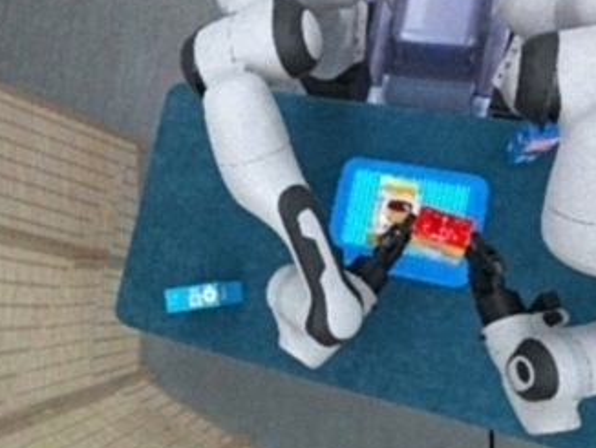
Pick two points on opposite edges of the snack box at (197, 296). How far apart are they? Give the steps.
Real size ~ 19.3 cm
Edges: (166, 301), (241, 290)
Size in the image = sqrt((241 - 166)**2 + (301 - 290)**2) = 76 px
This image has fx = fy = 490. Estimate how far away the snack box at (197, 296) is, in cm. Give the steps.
Depth = focal length * real size / size in the image = 490 * 19.3 / 76 = 124.4 cm
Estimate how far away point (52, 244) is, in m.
1.639
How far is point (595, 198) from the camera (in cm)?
52.1
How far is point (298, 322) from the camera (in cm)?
75.8
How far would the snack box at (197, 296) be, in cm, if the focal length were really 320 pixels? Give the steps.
Depth = focal length * real size / size in the image = 320 * 19.3 / 76 = 81.3 cm
